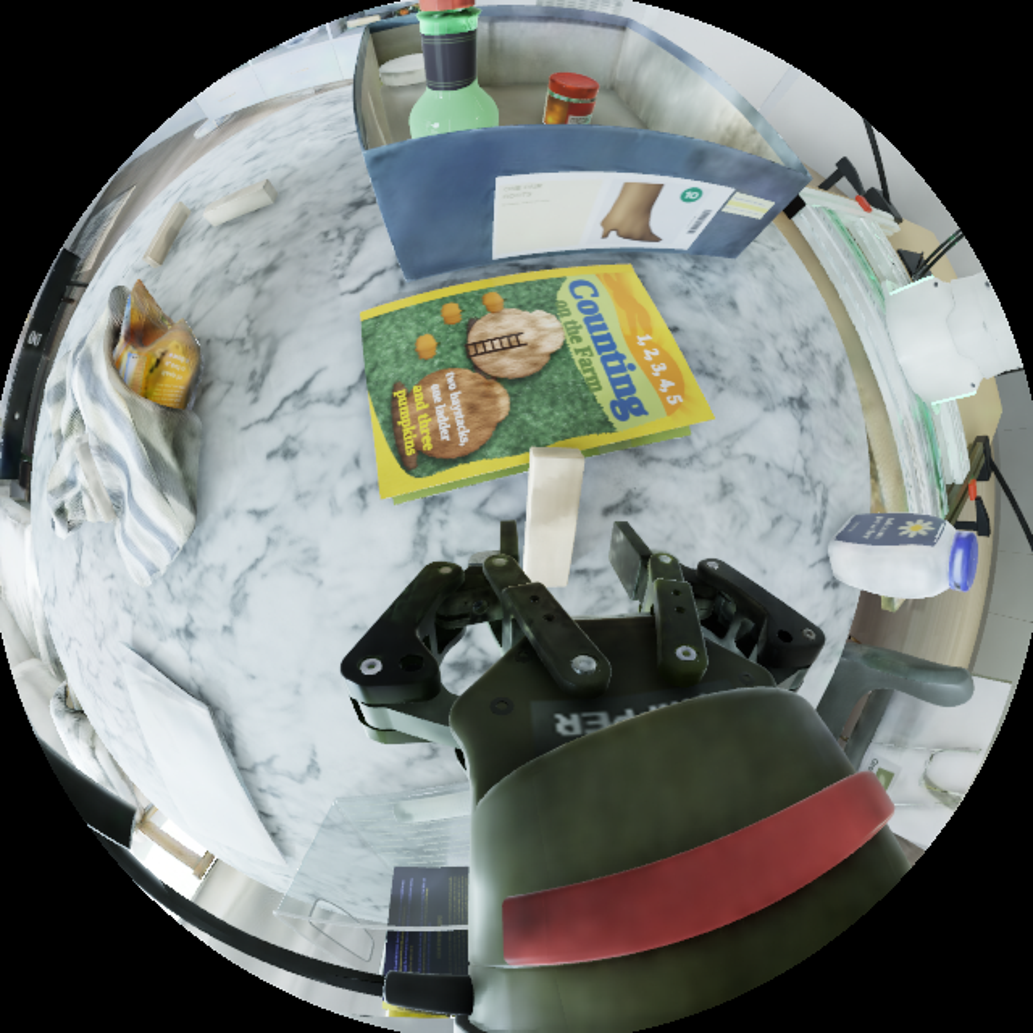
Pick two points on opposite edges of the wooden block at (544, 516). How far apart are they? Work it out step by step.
True size ≈ 2.6 cm
Endpoints: (526, 515), (577, 518)
Size in the image = √((577 - 526)² + (518 - 515)²) = 51 px
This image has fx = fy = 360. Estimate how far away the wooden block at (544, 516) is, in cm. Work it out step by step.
Distance from the camera = focal length × true size / size in the image = 360 × 2.6 / 51 = 18.4 cm
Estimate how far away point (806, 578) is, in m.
0.231
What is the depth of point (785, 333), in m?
0.224
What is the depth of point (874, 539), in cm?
18.2
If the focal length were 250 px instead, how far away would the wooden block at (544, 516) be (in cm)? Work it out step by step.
Distance from the camera = focal length × true size / size in the image = 250 × 2.6 / 51 = 12.7 cm
